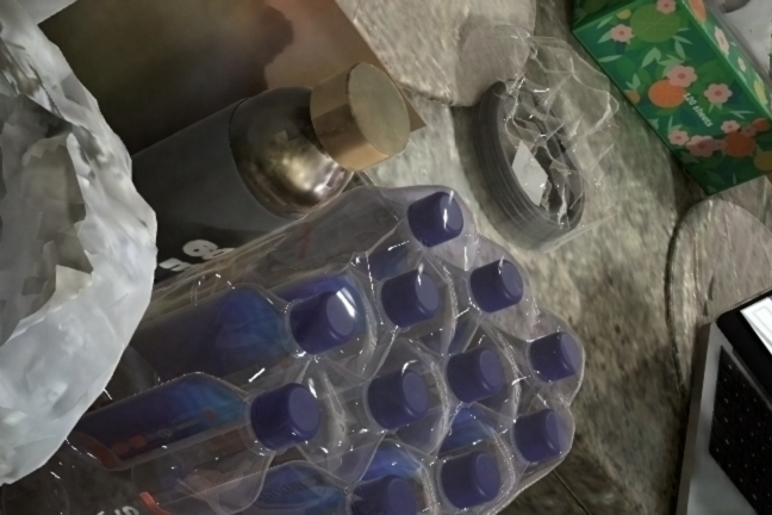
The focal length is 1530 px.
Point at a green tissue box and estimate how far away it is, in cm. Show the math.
Location: (653, 54)
Edges: (642, 117), (741, 34)
Apparent span = sqrt((741 - 642)^2 + (117 - 34)^2) = 129 px
Physical span: about 10.8 cm
Distance from the camera = focal length * physical span / apparent span = 1530 * 10.8 / 129 = 128.1 cm
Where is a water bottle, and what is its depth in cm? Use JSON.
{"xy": [155, 478], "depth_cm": 70.5}
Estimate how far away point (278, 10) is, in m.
0.79
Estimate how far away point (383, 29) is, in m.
0.98
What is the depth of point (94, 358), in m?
0.61
